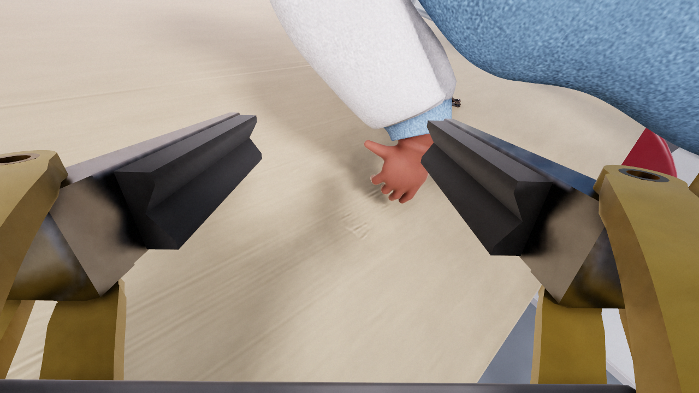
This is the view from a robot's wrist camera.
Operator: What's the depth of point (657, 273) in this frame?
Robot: 2.1 cm
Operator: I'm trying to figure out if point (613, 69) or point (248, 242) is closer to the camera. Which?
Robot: point (613, 69)
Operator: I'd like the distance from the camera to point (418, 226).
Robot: 22.4 cm
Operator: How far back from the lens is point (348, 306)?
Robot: 16.8 cm
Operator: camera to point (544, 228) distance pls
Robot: 5.5 cm
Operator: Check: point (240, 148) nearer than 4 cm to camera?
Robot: no
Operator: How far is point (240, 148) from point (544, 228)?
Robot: 10.4 cm
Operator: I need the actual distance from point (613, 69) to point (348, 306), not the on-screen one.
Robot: 17.9 cm
